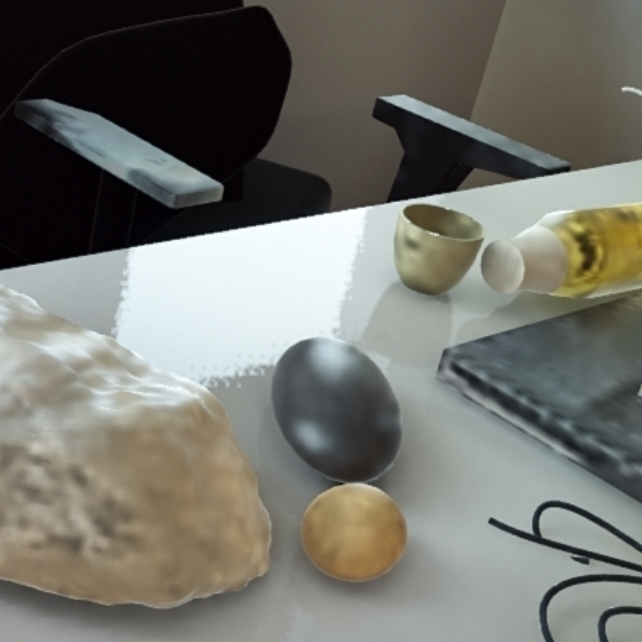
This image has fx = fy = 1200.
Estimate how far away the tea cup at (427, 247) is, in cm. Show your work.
True size: about 5.1 cm
Edges: (393, 236), (473, 263)
Size in the image = sqrt((473 - 393)^2 + (263 - 236)^2) = 84 px
Depth = focal length * true size / size in the image = 1200 * 5.1 / 84 = 72.9 cm
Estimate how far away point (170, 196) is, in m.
1.124
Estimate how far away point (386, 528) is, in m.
0.461
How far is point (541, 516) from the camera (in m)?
0.537
